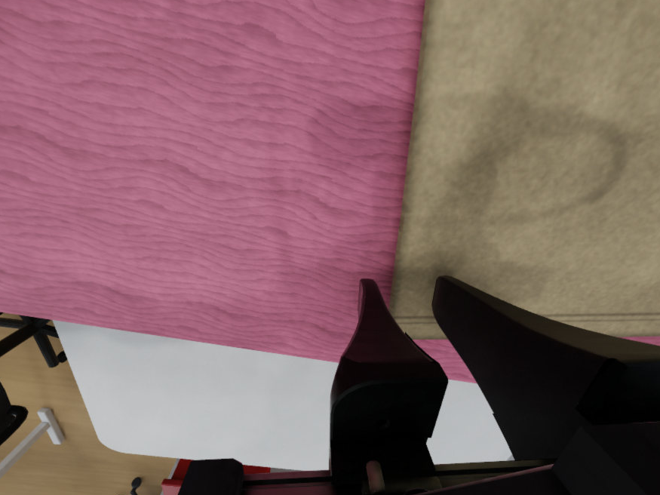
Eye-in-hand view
which nearer the point at (311,392) or the point at (409,158):
The point at (409,158).
estimated depth of the point at (237,244):
124 millimeters.
the point at (305,398) camera range:
288 millimeters.
the point at (526,416) observed depth:
74 millimeters.
range to the point at (312,225):
123 millimeters.
the point at (216,232) z-depth:
121 millimeters.
Euclidean distance the point at (409,158) to the point at (237,244):
97 millimeters.
